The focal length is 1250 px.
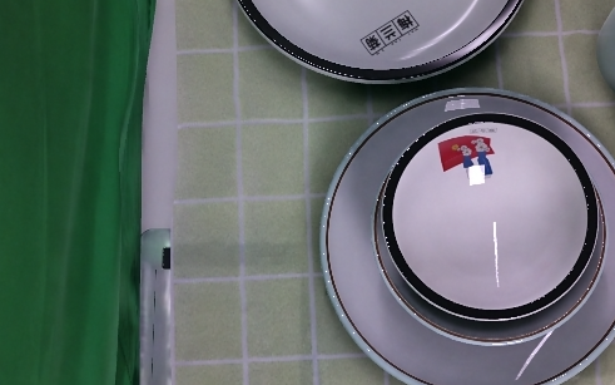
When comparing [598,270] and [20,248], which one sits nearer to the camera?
[20,248]

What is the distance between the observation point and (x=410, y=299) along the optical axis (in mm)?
672

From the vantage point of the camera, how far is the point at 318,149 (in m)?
0.735

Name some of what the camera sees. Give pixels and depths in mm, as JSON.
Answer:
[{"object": "white bowl", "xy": [466, 250], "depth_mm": 691}]

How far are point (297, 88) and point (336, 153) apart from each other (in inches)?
1.86

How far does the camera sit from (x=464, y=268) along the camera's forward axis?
68.5 cm

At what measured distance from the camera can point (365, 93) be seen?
2.439 ft

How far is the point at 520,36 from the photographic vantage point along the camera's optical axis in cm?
75.1

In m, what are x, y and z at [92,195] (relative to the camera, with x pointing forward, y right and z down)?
(0.663, -0.114, 0.001)

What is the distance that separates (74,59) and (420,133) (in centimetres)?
21.0

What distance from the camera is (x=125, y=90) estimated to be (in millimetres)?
703

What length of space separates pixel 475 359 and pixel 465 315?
58 mm

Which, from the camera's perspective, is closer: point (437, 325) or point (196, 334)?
point (437, 325)

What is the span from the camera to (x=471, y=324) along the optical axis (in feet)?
2.215

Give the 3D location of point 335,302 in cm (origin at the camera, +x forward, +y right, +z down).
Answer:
(68.6, 1.5, 6.1)

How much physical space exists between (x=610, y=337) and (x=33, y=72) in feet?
1.107

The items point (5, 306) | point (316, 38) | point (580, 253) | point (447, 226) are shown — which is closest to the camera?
point (5, 306)

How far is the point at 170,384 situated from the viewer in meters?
0.696
